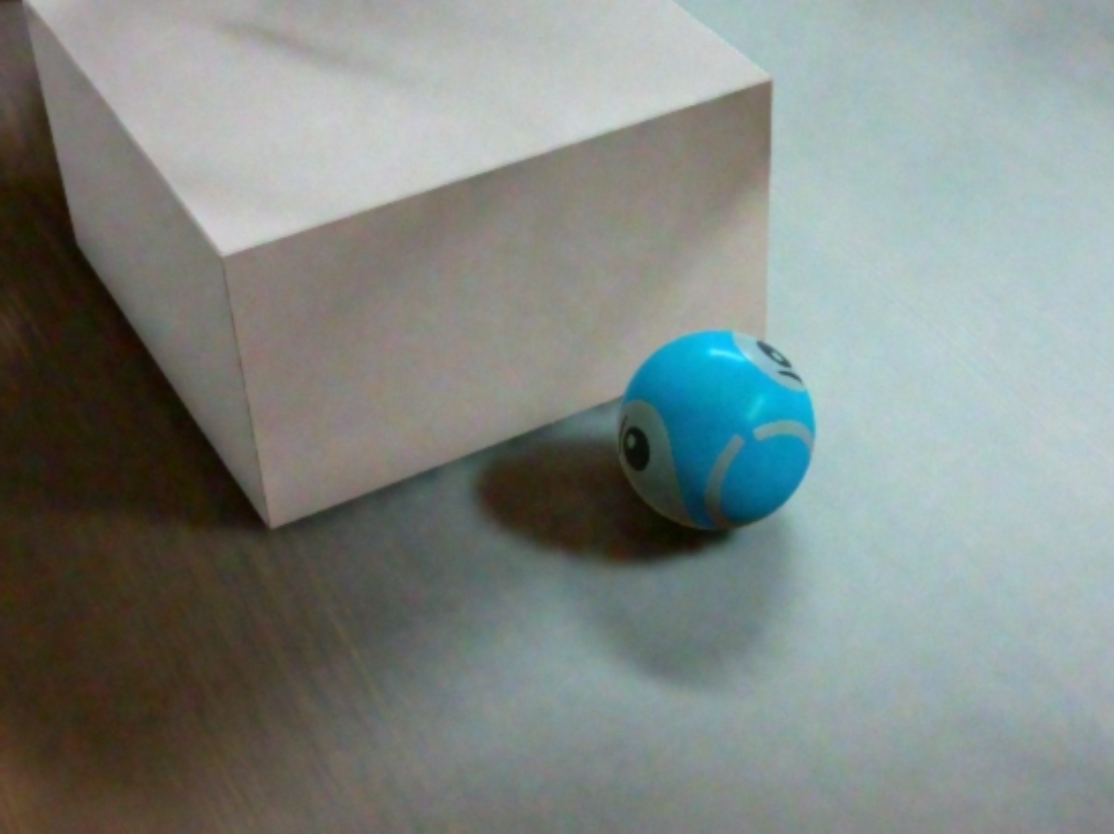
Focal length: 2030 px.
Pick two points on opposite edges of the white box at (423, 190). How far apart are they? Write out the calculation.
Real size ≈ 24.0 cm
Opposite edges: (97, 274), (773, 101)
Size in the image = √((773 − 97)² + (274 − 101)²) = 698 px
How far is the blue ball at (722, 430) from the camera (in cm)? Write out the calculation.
Real size ≈ 5.9 cm
Opposite edges: (615, 430), (815, 430)
Size in the image = 815 − 615 = 200 px
Distance from the camera = focal length × real size / size in the image = 2030 × 5.9 / 200 = 59.9 cm
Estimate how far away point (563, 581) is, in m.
0.61
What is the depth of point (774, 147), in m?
0.80
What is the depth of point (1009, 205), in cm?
76.4
